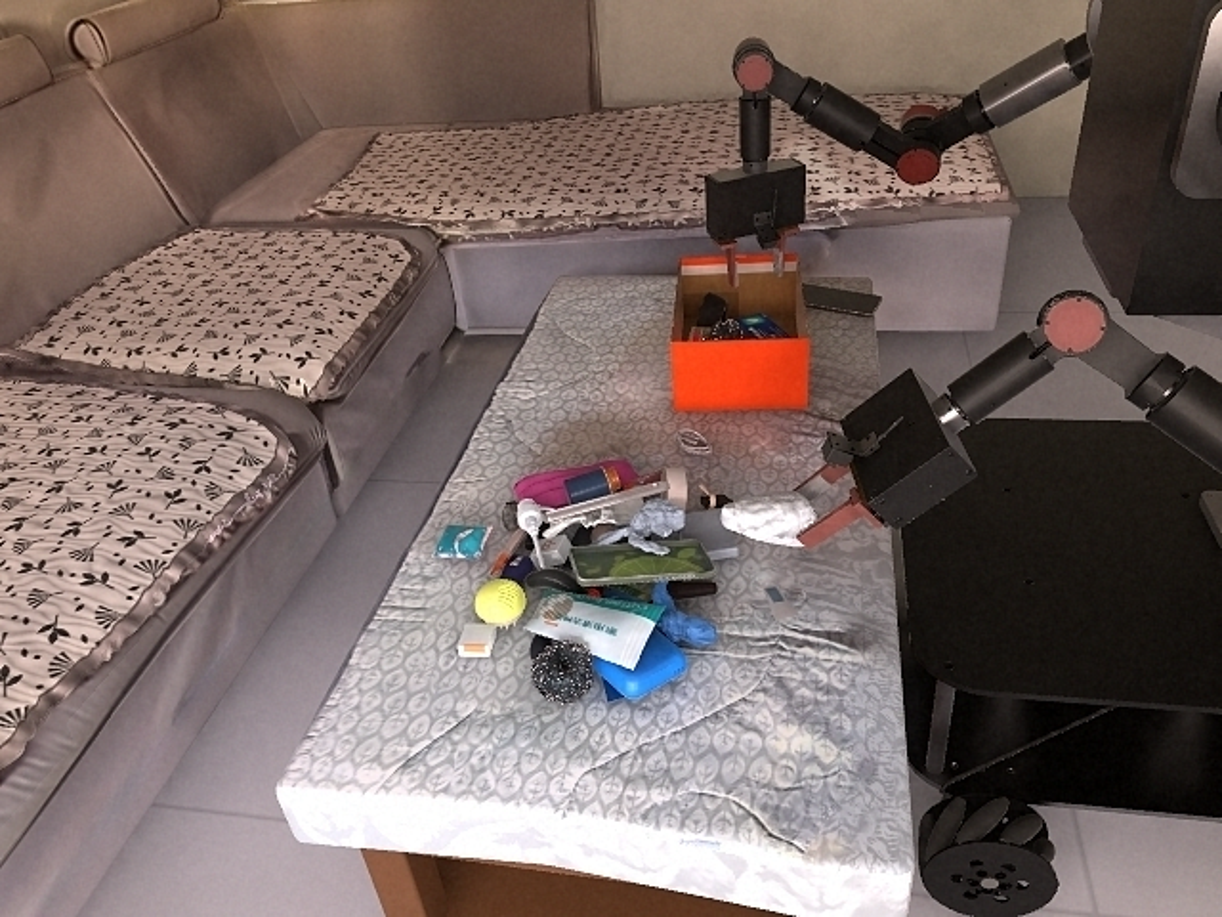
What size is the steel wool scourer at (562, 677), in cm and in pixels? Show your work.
True size ≈ 5.7 cm
Endpoints: (562, 641), (562, 702)
Size in the image = 702 − 641 = 61 px
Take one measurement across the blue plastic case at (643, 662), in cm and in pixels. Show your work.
True size ≈ 7.7 cm
Endpoints: (607, 681), (677, 646)
Size in the image = √((677 − 607)² + (681 − 646)²) = 78 px
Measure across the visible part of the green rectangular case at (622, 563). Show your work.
True size ≈ 15.2 cm
Endpoints: (572, 567), (710, 557)
Size in the image = √((710 − 572)² + (567 − 557)²) = 138 px
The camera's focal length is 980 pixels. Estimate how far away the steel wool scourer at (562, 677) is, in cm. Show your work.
Depth = focal length × true size / size in the image = 980 × 5.7 / 61 = 91.6 cm
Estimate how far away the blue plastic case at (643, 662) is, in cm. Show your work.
Depth = focal length × true size / size in the image = 980 × 7.7 / 78 = 96.7 cm
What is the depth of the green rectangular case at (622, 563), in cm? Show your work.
Depth = focal length × true size / size in the image = 980 × 15.2 / 138 = 107.9 cm
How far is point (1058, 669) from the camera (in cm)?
105.9
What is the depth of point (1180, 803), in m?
1.105
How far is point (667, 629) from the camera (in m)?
0.993
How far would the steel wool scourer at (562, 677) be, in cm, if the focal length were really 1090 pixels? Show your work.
Depth = focal length × true size / size in the image = 1090 × 5.7 / 61 = 101.9 cm
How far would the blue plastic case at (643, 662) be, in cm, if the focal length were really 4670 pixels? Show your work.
Depth = focal length × true size / size in the image = 4670 × 7.7 / 78 = 461.0 cm
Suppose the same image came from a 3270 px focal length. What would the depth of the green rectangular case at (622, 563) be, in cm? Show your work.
Depth = focal length × true size / size in the image = 3270 × 15.2 / 138 = 360.2 cm
